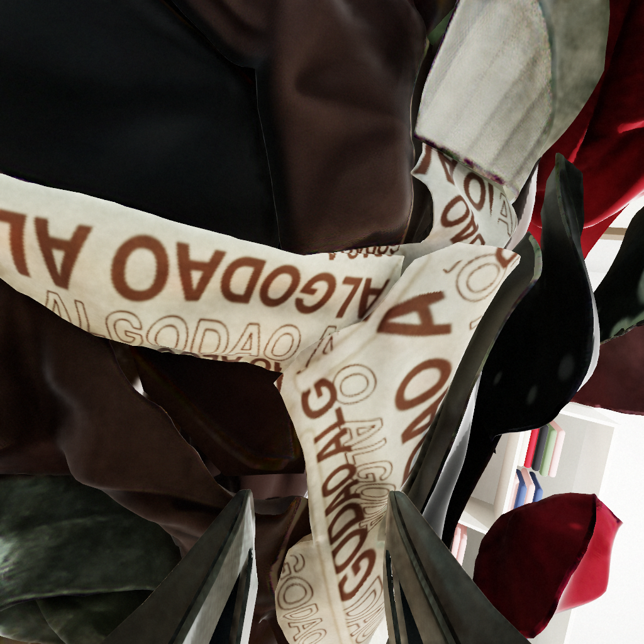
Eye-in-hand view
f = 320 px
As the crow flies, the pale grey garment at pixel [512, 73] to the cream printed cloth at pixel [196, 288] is 10.1 centimetres.
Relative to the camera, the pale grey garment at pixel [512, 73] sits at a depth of 8.7 centimetres.
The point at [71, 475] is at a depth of 13.5 centimetres.
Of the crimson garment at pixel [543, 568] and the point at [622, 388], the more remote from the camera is the point at [622, 388].
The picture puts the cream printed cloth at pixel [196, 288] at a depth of 8.0 centimetres.
